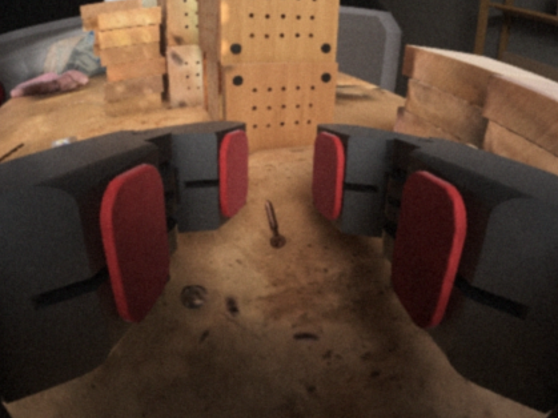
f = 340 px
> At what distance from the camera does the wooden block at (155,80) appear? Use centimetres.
32.8 centimetres or so.
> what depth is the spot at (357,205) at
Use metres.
The depth is 0.124 metres.
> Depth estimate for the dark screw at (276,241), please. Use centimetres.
Close to 16.1 centimetres.
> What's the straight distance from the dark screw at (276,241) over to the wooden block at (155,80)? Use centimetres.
Somewhere around 26.3 centimetres.
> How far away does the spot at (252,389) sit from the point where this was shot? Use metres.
0.102 metres, roughly.
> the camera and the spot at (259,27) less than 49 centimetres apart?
yep
